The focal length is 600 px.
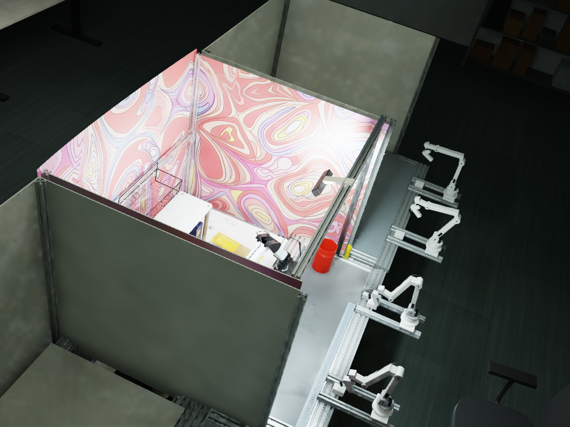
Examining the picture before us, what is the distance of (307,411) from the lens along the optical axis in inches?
108.73

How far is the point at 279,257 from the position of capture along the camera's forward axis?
322.0 centimetres

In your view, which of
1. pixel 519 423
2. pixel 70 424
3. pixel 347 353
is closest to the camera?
pixel 70 424

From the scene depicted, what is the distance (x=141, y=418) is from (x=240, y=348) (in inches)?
24.12

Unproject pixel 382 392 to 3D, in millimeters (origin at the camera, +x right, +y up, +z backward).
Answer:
(443, -820, -2749)

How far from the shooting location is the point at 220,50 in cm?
341.9

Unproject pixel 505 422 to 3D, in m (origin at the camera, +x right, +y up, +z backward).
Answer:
(1.187, -1.130, -3.246)

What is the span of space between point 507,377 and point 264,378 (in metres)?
1.517

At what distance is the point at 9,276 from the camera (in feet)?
7.535

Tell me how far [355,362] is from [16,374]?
2.122m

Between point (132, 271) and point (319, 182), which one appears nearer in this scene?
point (132, 271)

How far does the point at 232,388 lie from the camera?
2537 mm

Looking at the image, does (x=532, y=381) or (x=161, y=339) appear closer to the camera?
(x=161, y=339)

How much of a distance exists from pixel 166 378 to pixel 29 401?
57.5 centimetres

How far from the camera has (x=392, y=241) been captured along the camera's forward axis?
373.7cm

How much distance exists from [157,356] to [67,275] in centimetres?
51.5

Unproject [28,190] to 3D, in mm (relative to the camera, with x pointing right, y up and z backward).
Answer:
(-935, 84, -2197)

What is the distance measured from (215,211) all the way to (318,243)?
5.139 ft

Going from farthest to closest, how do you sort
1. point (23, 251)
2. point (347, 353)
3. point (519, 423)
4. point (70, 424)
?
point (519, 423)
point (347, 353)
point (70, 424)
point (23, 251)

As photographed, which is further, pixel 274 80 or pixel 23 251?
pixel 274 80

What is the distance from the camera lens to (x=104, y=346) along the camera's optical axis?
2.738 meters

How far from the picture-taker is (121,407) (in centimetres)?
260.6

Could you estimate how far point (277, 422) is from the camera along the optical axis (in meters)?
2.704
